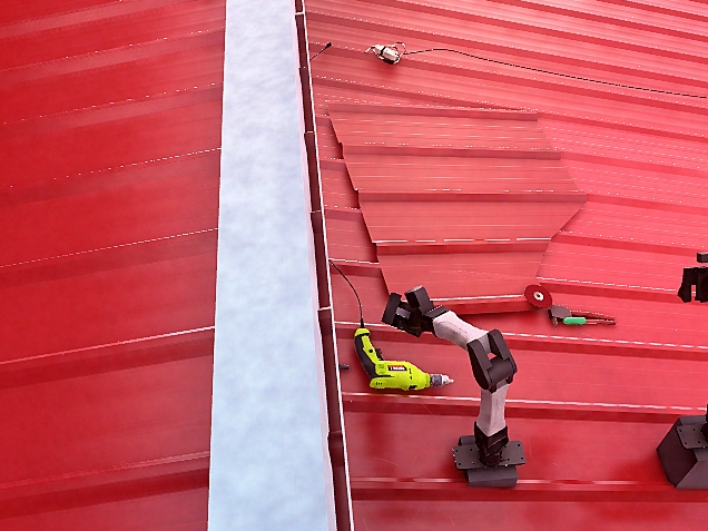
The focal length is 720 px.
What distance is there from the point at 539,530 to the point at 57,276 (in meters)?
1.445

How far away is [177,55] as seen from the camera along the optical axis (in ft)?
6.728

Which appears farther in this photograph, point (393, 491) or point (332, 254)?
point (332, 254)

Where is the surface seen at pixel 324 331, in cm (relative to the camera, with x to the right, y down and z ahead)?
(-5.6, 12.5, 136.2)

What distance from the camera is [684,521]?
2.149 metres

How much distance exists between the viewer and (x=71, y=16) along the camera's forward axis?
88.44 inches

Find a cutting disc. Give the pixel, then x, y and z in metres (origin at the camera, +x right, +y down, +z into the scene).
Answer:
(532, 294), at (0.633, 0.102, 2.541)

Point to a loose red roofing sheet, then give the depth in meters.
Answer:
(503, 164), 3.053 meters

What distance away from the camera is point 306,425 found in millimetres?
1156

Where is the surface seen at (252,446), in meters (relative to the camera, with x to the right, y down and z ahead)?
(-0.163, 0.290, 1.147)

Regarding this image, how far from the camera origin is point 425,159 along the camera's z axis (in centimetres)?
294.2

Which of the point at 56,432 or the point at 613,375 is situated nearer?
the point at 56,432

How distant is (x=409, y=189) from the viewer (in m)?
2.751

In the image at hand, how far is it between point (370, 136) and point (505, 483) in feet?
4.976

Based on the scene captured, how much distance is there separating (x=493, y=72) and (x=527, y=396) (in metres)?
1.835

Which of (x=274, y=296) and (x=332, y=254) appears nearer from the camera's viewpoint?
(x=274, y=296)

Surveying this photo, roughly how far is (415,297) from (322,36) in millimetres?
1859

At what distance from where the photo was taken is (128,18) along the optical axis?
2.222 metres

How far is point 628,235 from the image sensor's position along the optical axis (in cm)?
299.2
